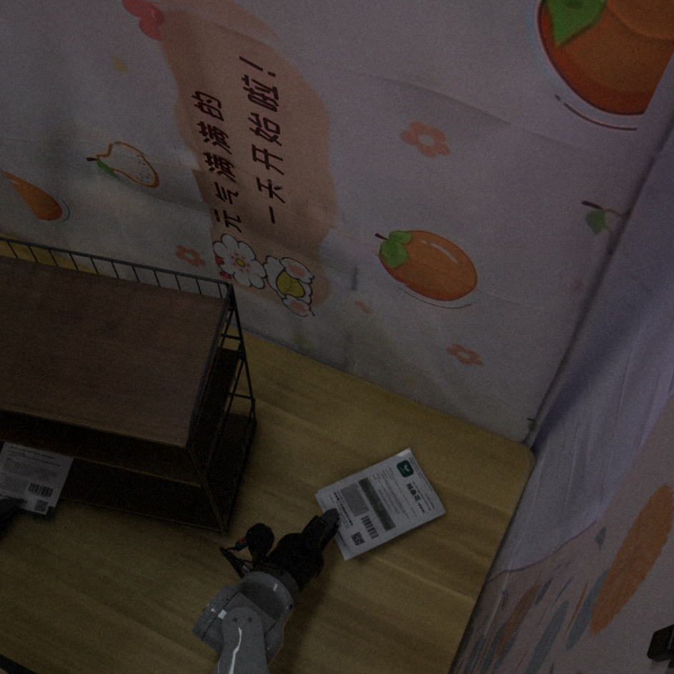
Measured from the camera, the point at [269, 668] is 1.35 m away.
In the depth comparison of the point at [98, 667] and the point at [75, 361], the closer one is the point at [75, 361].
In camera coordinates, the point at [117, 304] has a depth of 1.11 m.
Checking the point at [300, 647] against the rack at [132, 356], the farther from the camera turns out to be the point at [300, 647].
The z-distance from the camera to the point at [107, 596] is 1.39 m.
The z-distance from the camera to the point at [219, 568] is 1.41 m.
